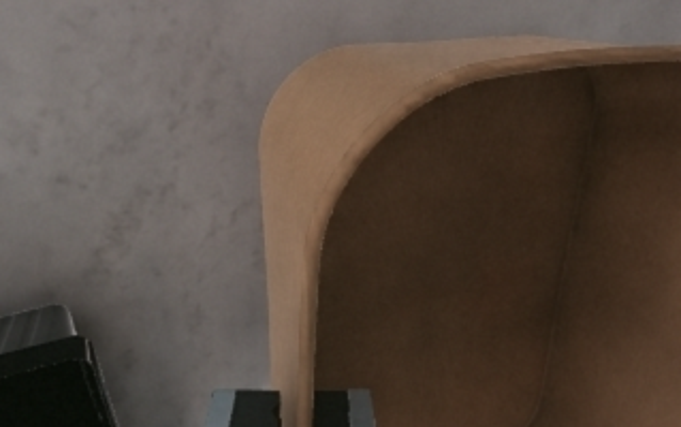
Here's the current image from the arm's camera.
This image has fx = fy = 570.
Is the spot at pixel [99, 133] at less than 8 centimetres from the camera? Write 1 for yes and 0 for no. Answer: 0
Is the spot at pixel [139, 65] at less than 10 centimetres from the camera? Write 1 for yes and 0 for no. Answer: 0
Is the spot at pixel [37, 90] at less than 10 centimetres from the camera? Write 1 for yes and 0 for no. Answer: 0
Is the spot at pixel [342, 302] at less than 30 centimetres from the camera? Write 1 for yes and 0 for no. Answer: 1
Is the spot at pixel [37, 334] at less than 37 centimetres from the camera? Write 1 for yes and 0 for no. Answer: 1
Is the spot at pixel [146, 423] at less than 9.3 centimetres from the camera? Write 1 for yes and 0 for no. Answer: 0
